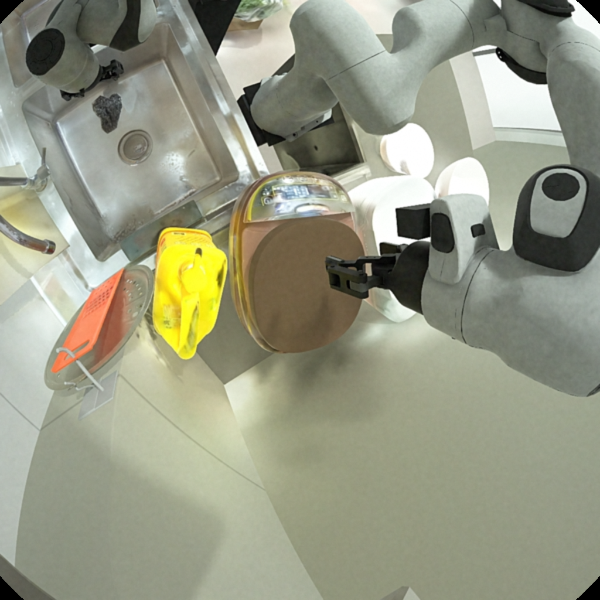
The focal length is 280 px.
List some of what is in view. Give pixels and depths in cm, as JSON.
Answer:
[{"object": "grater", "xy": [91, 325], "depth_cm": 30.4}, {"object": "rounded container", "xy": [319, 209], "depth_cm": 49.0}]

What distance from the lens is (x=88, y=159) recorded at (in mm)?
606

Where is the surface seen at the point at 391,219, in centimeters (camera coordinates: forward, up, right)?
(58.4, 17.9, 20.2)

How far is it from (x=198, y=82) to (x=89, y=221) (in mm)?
453

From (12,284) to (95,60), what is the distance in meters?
0.413

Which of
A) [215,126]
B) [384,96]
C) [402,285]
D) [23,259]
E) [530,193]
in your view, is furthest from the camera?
[215,126]

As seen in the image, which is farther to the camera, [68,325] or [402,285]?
[68,325]

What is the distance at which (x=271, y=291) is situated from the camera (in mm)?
493

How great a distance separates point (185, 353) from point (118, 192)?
2.106 feet

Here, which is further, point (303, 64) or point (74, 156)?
point (74, 156)

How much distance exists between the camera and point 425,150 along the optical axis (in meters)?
0.700

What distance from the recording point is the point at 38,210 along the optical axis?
0.413 m

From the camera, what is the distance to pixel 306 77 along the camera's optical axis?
355mm

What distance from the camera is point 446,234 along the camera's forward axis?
19.6 centimetres

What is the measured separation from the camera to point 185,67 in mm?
486

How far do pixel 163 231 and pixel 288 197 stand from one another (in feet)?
0.942

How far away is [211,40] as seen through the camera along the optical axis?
2.120ft

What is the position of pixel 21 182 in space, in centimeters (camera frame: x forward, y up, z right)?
(32.3, 23.2, -54.9)
